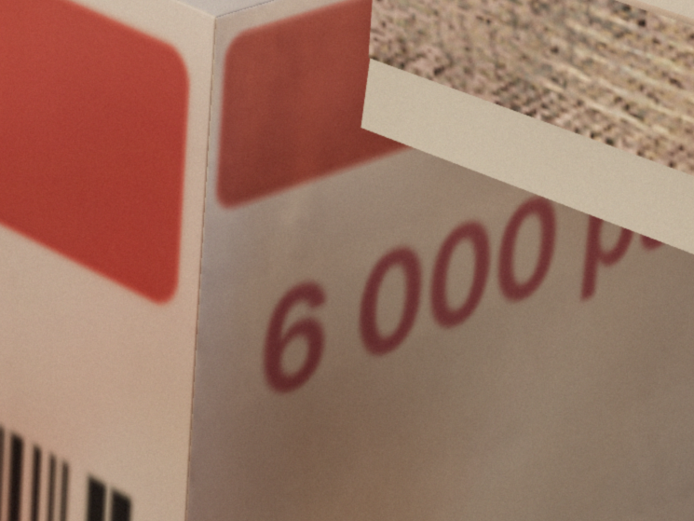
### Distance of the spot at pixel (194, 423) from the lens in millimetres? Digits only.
797

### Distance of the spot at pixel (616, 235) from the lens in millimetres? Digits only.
889

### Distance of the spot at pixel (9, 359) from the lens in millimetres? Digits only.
835

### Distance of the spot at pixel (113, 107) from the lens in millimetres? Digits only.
791

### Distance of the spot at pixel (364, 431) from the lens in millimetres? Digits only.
841

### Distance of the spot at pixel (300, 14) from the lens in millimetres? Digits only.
780

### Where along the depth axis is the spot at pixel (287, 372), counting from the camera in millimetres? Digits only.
815

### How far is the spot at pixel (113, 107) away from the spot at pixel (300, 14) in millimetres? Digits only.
46

